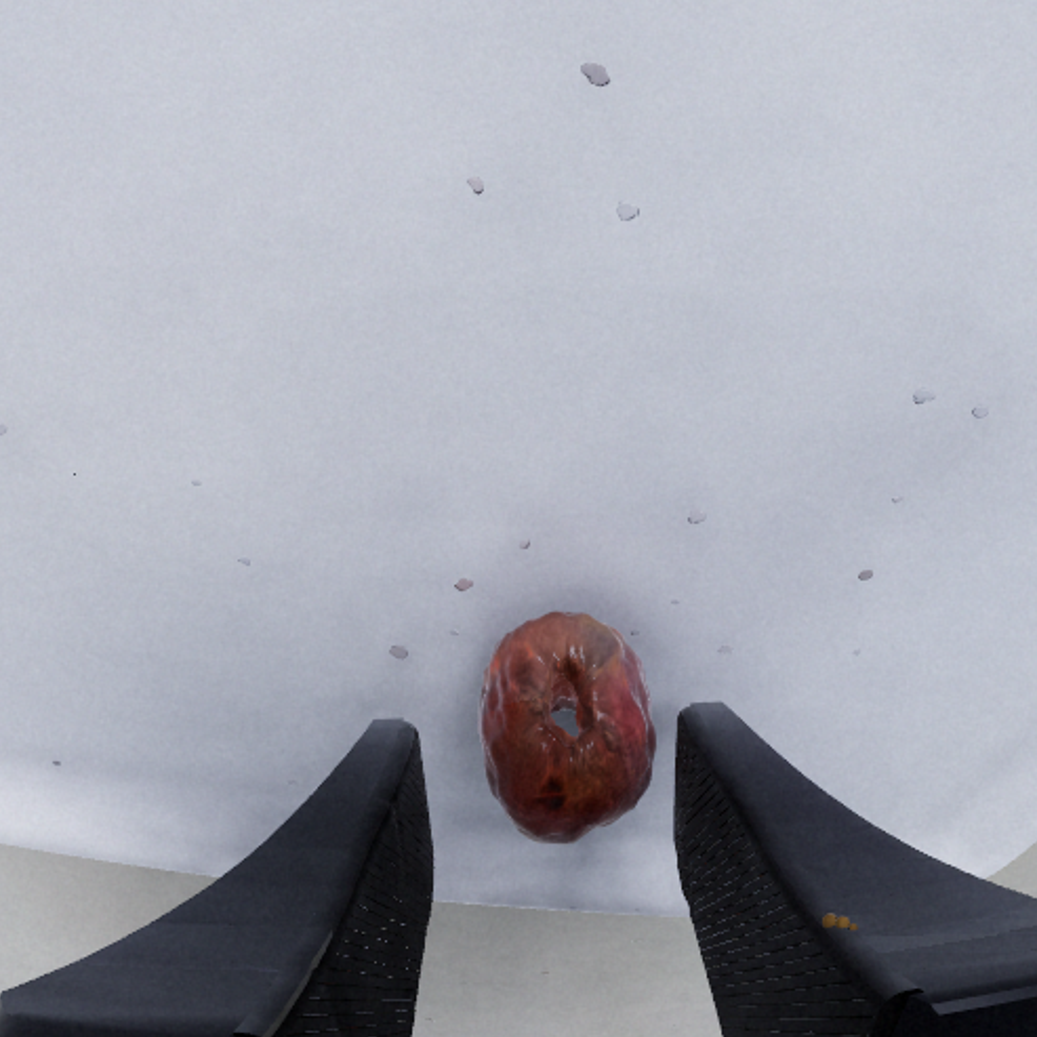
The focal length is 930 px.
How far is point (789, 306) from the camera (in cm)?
8.5
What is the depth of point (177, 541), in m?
0.11
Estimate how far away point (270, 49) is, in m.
0.06
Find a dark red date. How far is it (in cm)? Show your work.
Position in the image: (602, 672)
Edge pixels: (548, 612), (583, 836)
Size in the image = √((583 − 548)² + (836 − 612)²) = 227 px
Physical size ≈ 2.8 cm
Distance = focal length × physical size / size in the image = 930 × 2.8 / 227 = 11.5 cm
